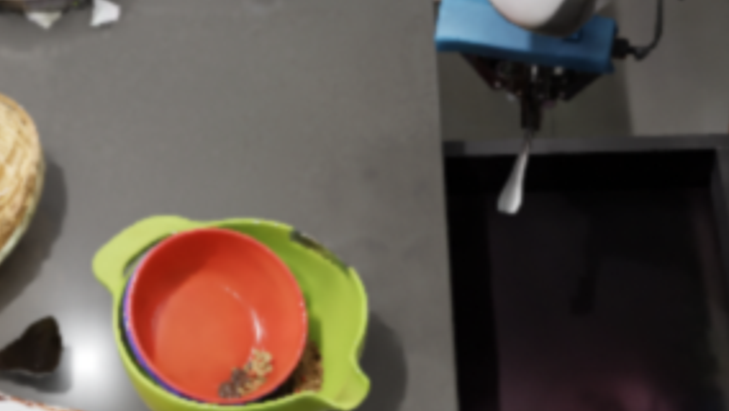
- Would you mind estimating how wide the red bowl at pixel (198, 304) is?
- about 0.4 feet
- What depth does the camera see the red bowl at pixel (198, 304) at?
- about 5.5 feet
